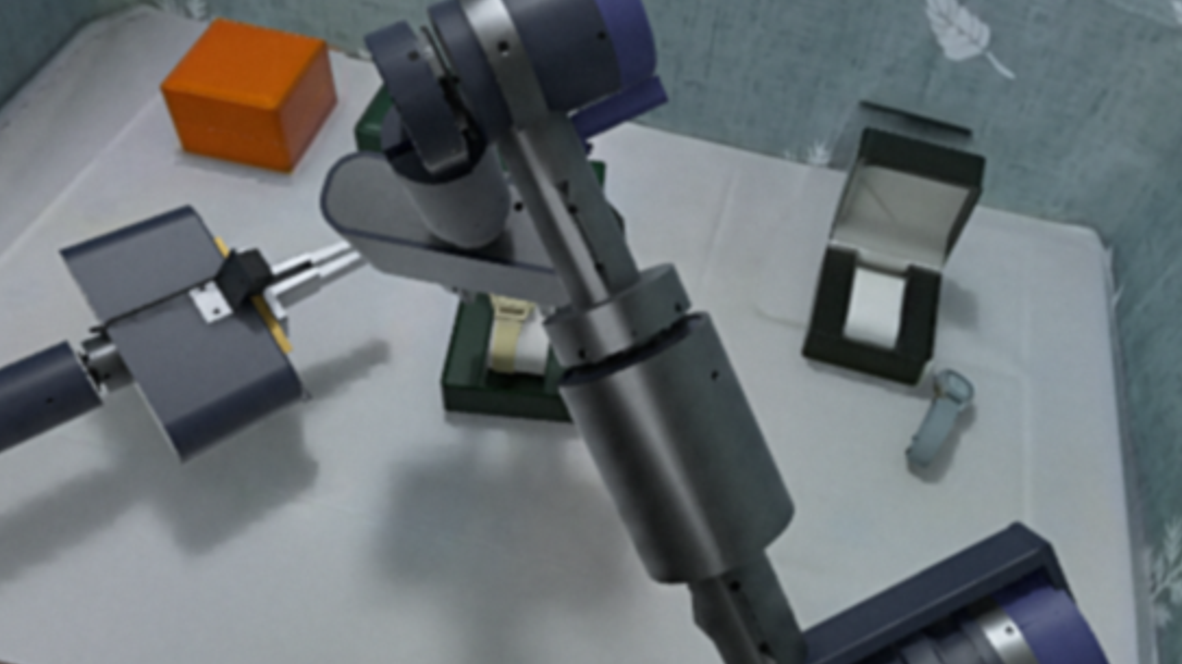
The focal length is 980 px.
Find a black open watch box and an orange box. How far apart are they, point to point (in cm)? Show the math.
Black open watch box: pixel (917, 212), depth ≈ 85.6 cm
Orange box: pixel (212, 92), depth ≈ 82.3 cm
Offset in the image plane ≈ 60.5 cm
Depth offset = 85.6 - 82.3 = 3.3 cm
Total distance = √(offset in the image plane² + depth offset²) = √(60.5² + 3.3²) = 60.6 cm
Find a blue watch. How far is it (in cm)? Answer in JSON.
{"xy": [952, 399], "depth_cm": 78.7}
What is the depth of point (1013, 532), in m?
0.47
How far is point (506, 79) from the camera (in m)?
0.37
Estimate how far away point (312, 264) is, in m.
0.69
